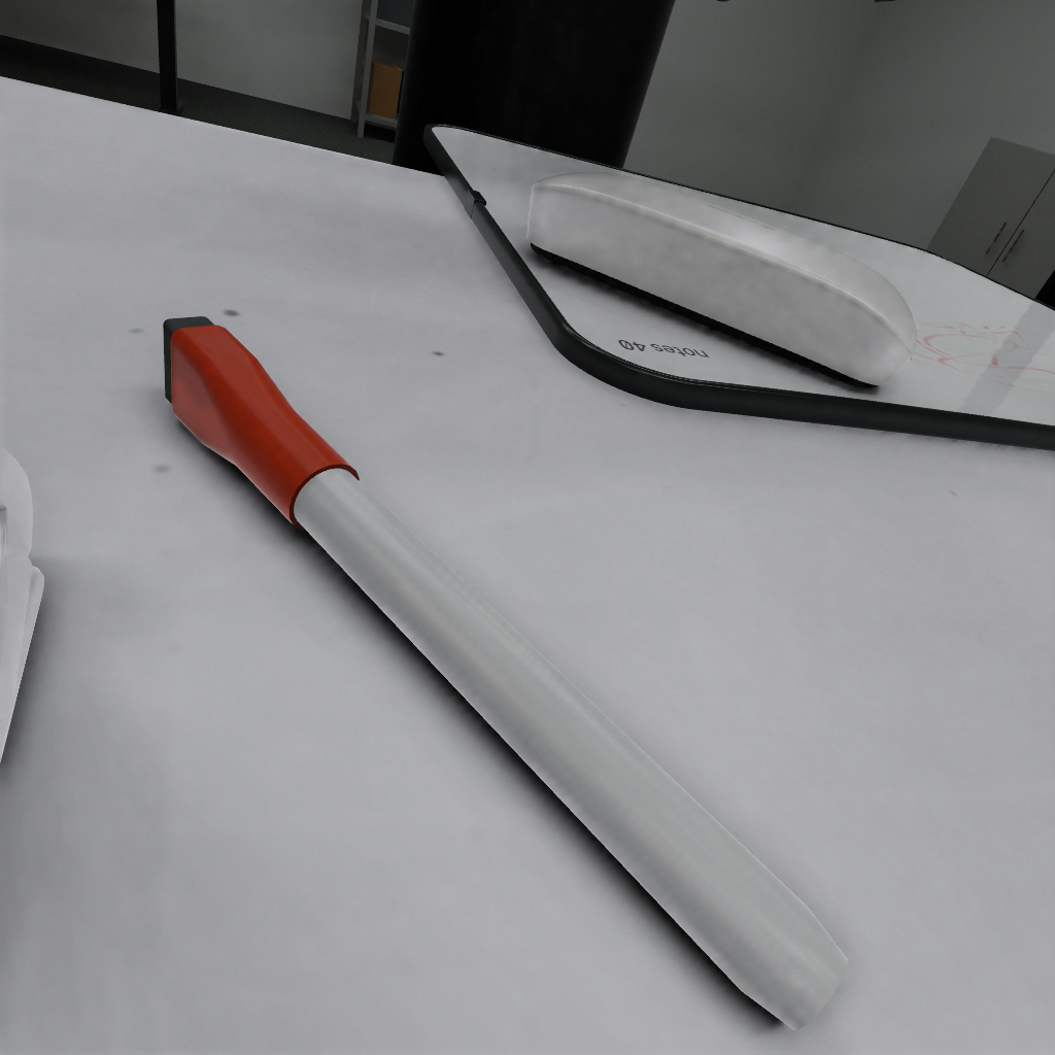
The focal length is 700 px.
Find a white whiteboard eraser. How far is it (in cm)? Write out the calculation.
Pixel: (874, 329)
Edge pixels: (531, 189), (915, 347)
Span in pixels = √((915 - 531)² + (347 - 189)²) = 415 px
True span ≈ 12.0 cm
Distance from the camera = focal length × true span / span in pixels = 700 × 12.0 / 415 = 20.2 cm
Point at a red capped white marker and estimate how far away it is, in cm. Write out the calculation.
Pixel: (468, 648)
Edge pixels: (307, 482), (827, 1001)
Span in pixels = √((827 - 307)² + (1001 - 482)²) = 735 px
True span ≈ 8.0 cm
Distance from the camera = focal length × true span / span in pixels = 700 × 8.0 / 735 = 7.6 cm
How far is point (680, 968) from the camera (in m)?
0.068
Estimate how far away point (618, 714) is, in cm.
9.2
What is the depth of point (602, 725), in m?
0.075
